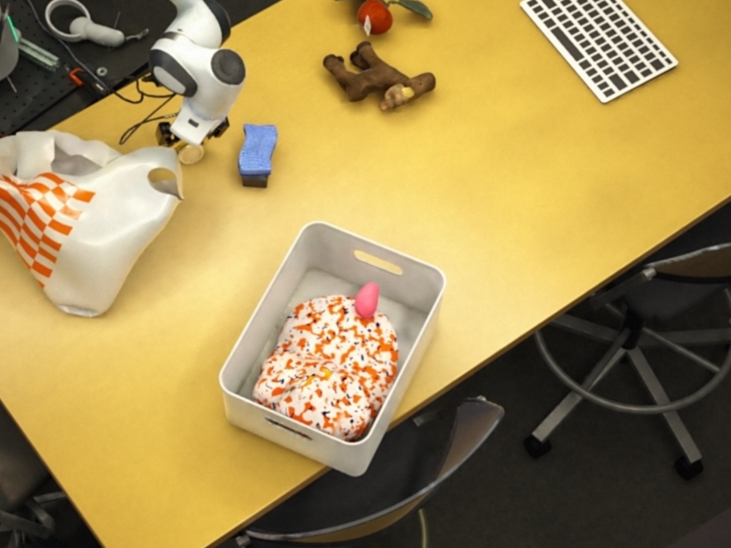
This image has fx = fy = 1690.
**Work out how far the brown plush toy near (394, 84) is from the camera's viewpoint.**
Looking through the camera, the brown plush toy near (394, 84) is about 342 cm away.

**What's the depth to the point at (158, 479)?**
Seen from the camera, the point at (158, 479) lies at a depth of 302 cm.

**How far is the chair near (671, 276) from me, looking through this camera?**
Along the camera's viewing axis, the chair near (671, 276) is 335 cm out.

